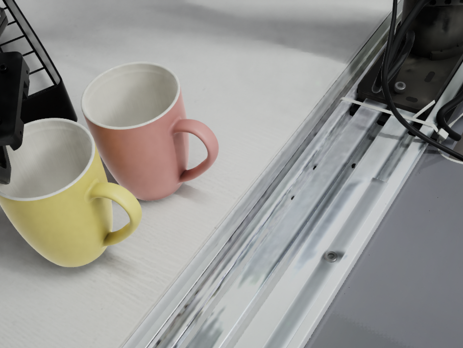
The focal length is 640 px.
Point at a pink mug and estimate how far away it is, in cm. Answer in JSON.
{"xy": [143, 92], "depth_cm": 56.8}
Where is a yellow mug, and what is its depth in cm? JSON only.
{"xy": [61, 226], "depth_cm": 46.4}
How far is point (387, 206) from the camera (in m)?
0.529
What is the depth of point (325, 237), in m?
0.513
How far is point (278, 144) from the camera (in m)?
0.605
